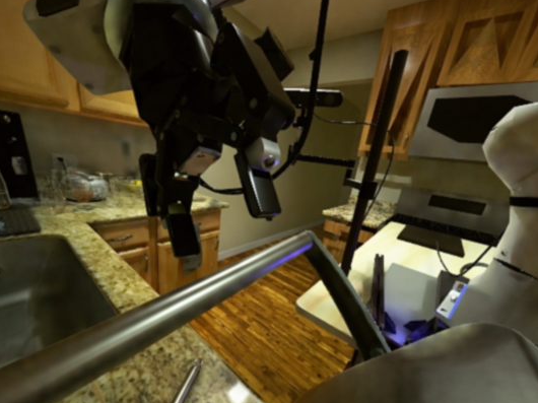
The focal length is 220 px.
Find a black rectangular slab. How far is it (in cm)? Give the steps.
Position in the image: (9, 125)
Endpoints: (0, 109), (23, 206)
Size in pixels = √((23 − 0)² + (206 − 109)²) = 100 px
Actual size ≈ 44.3 cm
Depth = focal length × actual size ÷ size in pixels = 220 × 44.3 ÷ 100 = 97.5 cm
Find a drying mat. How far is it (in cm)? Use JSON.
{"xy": [16, 225], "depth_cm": 82.9}
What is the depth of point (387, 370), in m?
0.138
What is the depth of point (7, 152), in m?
1.025
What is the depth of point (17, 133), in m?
1.037
